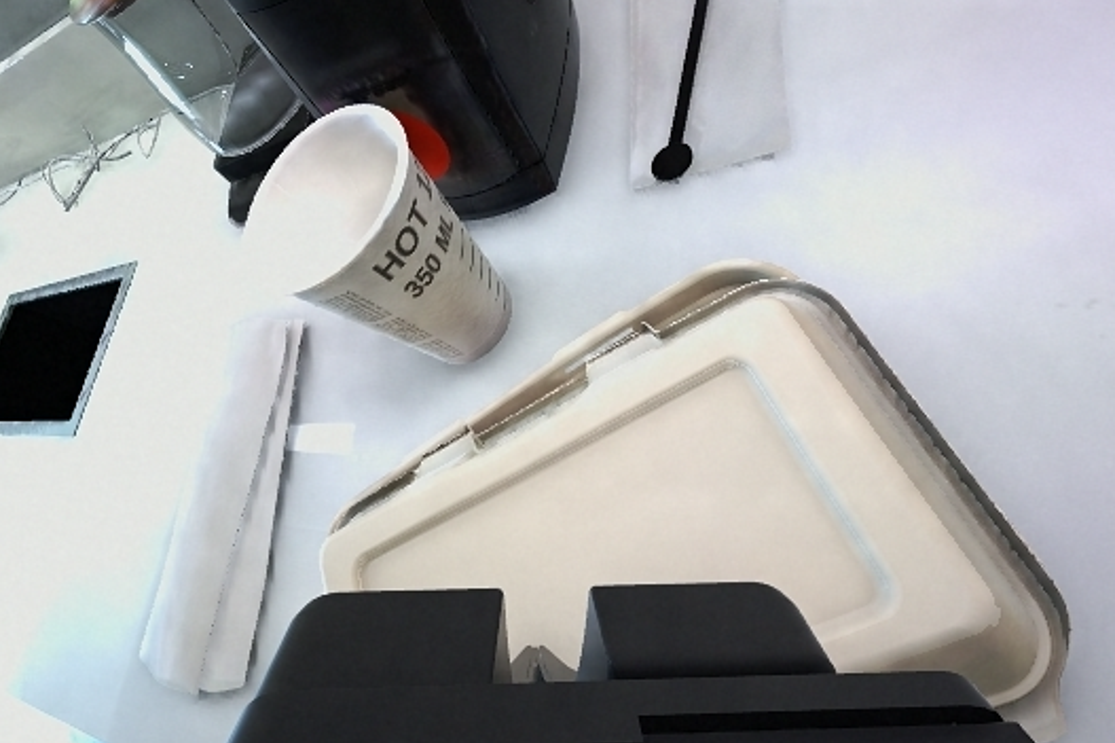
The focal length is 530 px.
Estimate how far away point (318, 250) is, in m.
0.267
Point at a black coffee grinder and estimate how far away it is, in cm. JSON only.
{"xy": [525, 83], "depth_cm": 27.0}
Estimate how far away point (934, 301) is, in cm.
21.4
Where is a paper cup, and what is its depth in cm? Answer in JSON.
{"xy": [356, 185], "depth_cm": 26.4}
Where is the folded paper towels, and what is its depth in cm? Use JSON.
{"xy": [233, 572], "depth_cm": 32.8}
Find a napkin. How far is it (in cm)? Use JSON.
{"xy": [737, 34], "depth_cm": 29.1}
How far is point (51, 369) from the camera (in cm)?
69.0
